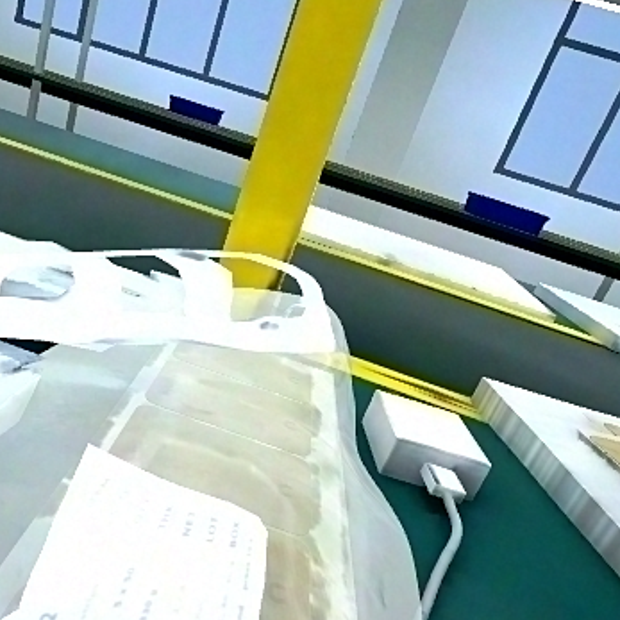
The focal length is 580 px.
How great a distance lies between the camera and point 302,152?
36.3 centimetres

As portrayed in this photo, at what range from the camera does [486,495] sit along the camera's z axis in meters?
0.311

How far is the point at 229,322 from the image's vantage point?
254 millimetres

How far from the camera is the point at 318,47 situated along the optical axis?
0.348m

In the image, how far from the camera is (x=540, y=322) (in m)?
0.841

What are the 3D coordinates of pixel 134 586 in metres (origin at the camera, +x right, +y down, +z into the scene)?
(-0.044, 0.069, 0.134)

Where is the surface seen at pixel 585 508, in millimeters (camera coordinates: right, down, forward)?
(131, 101, 314)

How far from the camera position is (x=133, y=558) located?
14.1cm

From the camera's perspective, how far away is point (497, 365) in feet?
1.873

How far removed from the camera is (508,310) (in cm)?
85.1

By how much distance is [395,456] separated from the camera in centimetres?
28.6
